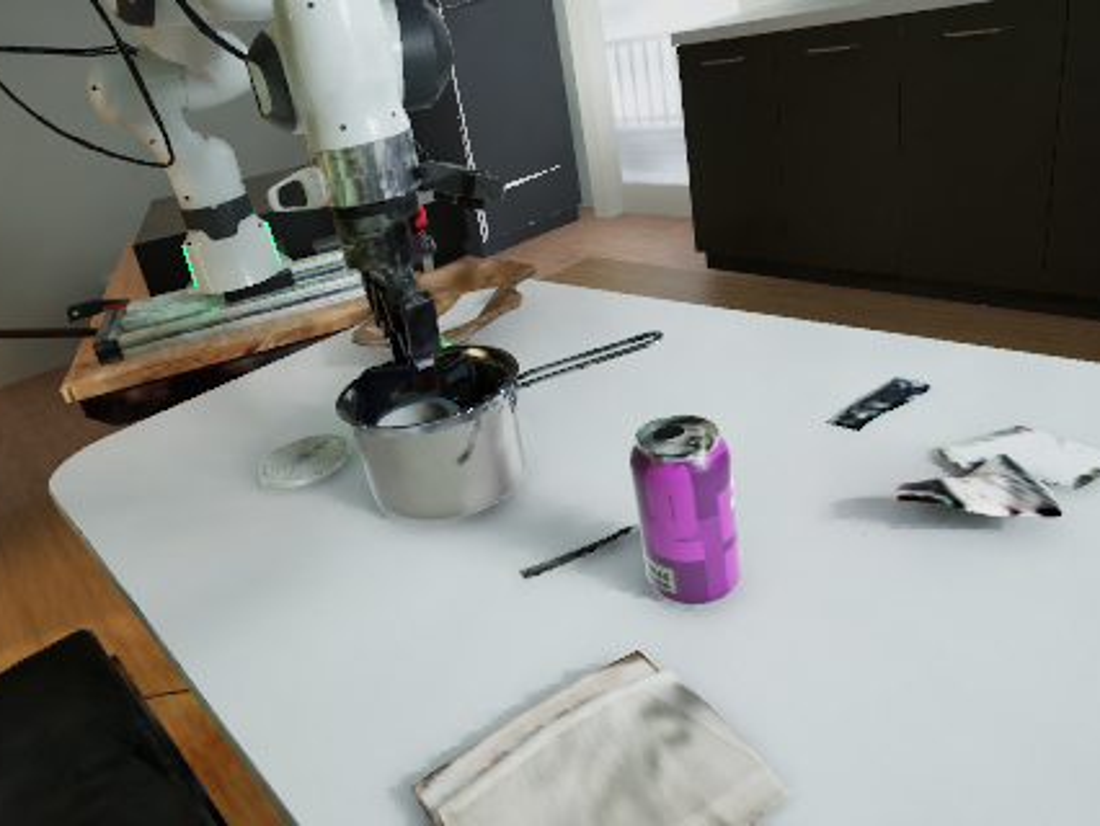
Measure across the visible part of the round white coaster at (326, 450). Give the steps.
Physical size ≈ 10.1 cm
Opposite edges: (258, 476), (348, 446)
Apparent size = √((348 − 258)² + (476 − 446)²) = 95 px
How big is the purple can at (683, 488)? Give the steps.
Physical size ≈ 13.0 cm
Opposite edges: (676, 415), (694, 604)
Apparent size = √((694 − 676)² + (604 − 415)²) = 190 px
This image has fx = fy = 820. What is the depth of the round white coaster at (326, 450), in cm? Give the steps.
Distance from the camera = focal length × physical size ÷ apparent size = 820 × 10.1 ÷ 95 = 87.2 cm
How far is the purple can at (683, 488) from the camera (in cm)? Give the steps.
Distance from the camera = focal length × physical size ÷ apparent size = 820 × 13.0 ÷ 190 = 56.1 cm
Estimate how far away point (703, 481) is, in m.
0.523
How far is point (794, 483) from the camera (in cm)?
67.6
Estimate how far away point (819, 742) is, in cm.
45.5
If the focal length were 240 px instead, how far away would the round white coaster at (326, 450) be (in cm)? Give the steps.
Distance from the camera = focal length × physical size ÷ apparent size = 240 × 10.1 ÷ 95 = 25.5 cm
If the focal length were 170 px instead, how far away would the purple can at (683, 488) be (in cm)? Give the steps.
Distance from the camera = focal length × physical size ÷ apparent size = 170 × 13.0 ÷ 190 = 11.6 cm
